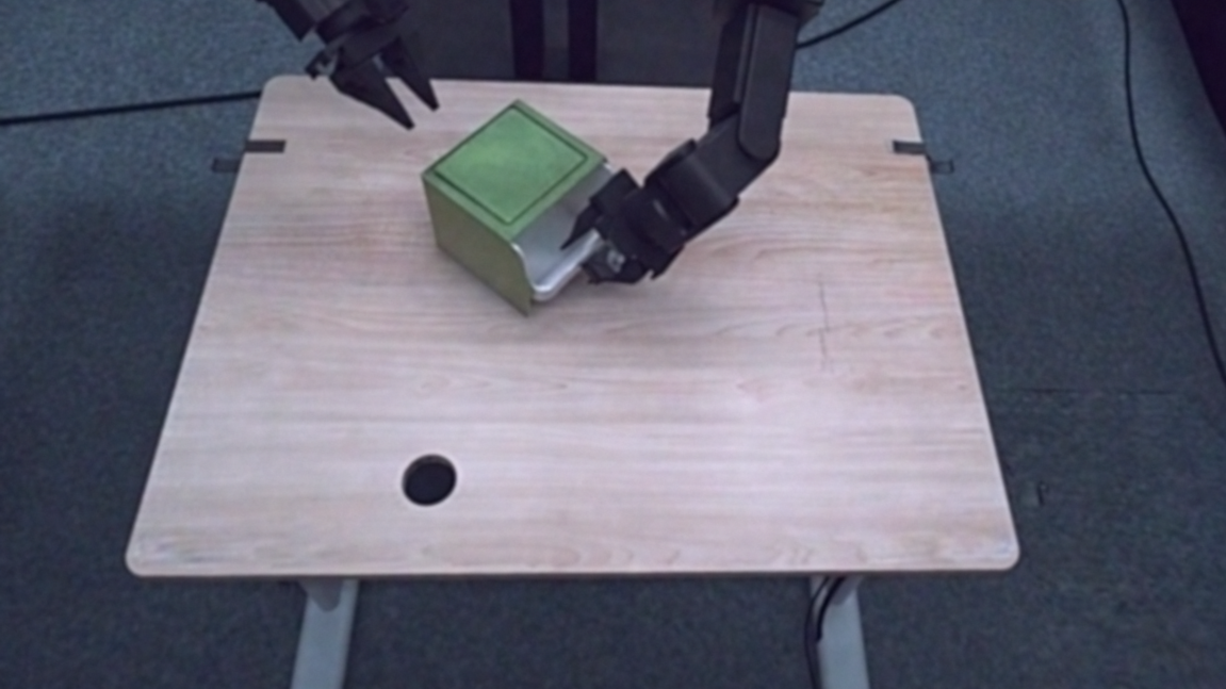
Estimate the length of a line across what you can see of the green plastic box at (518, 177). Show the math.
Actual size ≈ 18.2 cm
Opposite edges: (460, 266), (554, 123)
Apparent size = √((554 − 460)² + (266 − 123)²) = 171 px
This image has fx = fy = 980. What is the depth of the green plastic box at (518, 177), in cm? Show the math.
Distance = focal length × actual size ÷ apparent size = 980 × 18.2 ÷ 171 = 104.3 cm
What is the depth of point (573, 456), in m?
0.934
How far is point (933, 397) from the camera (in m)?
1.003
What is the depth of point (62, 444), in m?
1.525
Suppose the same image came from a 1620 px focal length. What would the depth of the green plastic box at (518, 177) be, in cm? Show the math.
Distance = focal length × actual size ÷ apparent size = 1620 × 18.2 ÷ 171 = 172.4 cm
